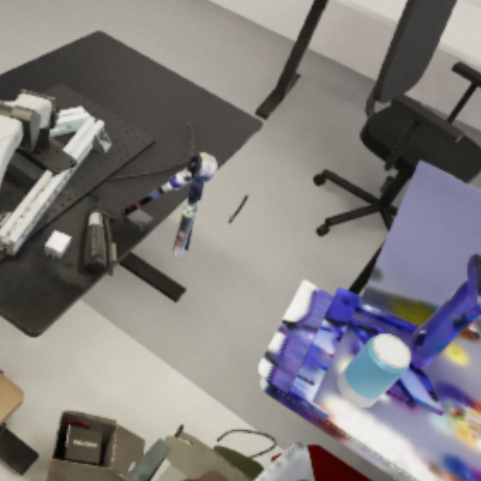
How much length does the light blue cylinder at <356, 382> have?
About 5.6 inches
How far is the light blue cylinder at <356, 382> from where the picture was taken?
About 41.1 inches
